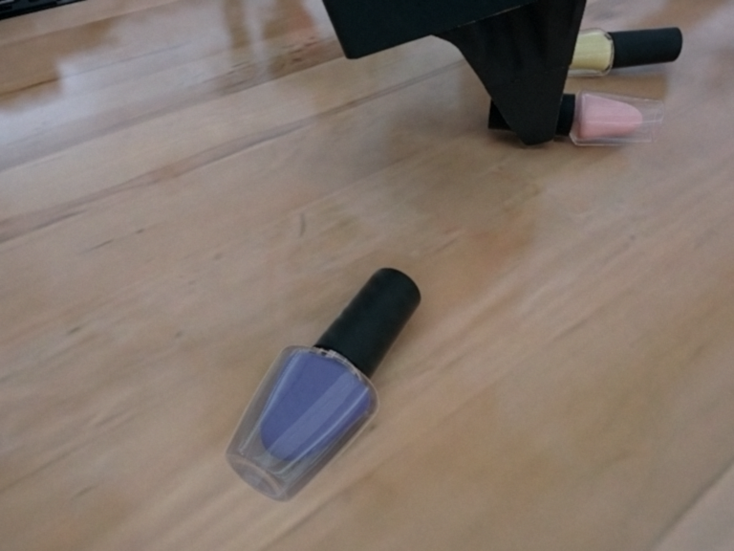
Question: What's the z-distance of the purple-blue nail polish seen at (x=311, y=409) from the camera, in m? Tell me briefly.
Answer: The depth is 0.118 meters.

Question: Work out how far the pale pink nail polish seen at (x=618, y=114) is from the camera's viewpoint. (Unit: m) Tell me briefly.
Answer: Somewhere near 0.204 meters.

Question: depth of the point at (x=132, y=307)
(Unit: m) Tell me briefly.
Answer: 0.166 meters.

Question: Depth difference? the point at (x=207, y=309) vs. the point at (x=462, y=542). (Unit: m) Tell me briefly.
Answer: Estimated 0.050 meters.

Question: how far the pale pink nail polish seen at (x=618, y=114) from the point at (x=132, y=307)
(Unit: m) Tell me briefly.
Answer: About 0.176 meters.

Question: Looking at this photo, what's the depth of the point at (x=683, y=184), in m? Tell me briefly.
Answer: Looks like 0.199 meters.

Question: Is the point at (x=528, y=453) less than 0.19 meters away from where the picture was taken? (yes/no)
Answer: Yes.

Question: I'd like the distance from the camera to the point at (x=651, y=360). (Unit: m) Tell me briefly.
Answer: Around 0.145 meters.

